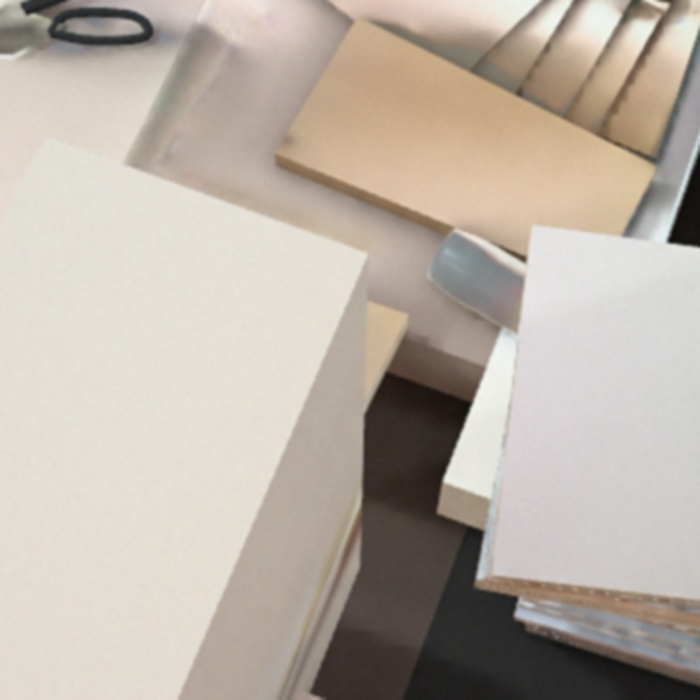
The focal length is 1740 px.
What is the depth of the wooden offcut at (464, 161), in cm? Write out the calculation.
Actual span ≈ 15.1 cm
Edge pixels: (431, 229), (502, 88)
Span in the image = sqrt((502 - 431)^2 + (229 - 88)^2) = 158 px
Distance from the camera = focal length * actual span / span in the image = 1740 * 15.1 / 158 = 166.3 cm
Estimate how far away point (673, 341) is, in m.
1.33
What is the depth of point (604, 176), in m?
1.58
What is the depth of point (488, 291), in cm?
150.2
